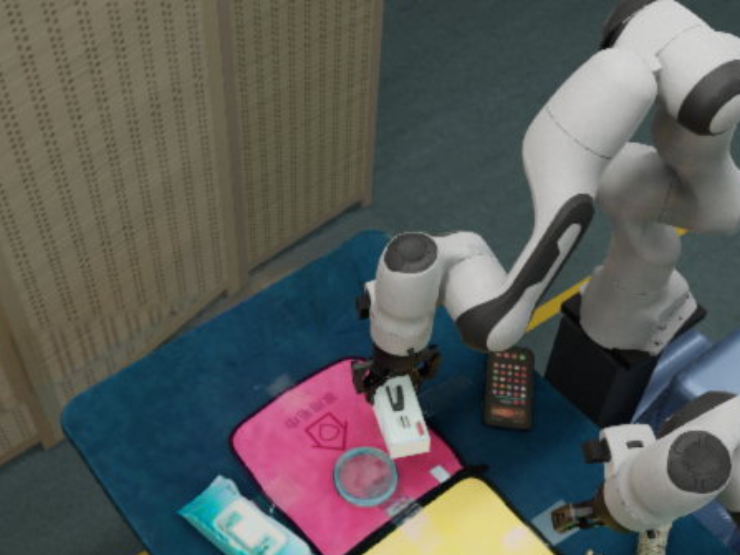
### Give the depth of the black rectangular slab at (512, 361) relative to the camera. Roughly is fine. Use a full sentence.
The black rectangular slab at (512, 361) is at a depth of 177 centimeters.

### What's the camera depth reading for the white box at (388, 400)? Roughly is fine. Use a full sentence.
The estimated depth of the white box at (388, 400) from the camera is 155 centimeters.

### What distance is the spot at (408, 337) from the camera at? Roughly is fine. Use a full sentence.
In this image, the depth of the spot at (408, 337) is roughly 141 centimeters.

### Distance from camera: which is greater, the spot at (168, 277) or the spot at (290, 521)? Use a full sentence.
Checking the spot at (168, 277) against the spot at (290, 521), the farther from the camera turns out to be the spot at (168, 277).

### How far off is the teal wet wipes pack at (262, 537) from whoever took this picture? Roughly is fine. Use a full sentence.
The depth of the teal wet wipes pack at (262, 537) is 150 centimeters.

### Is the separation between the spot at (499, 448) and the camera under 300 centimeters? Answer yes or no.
yes

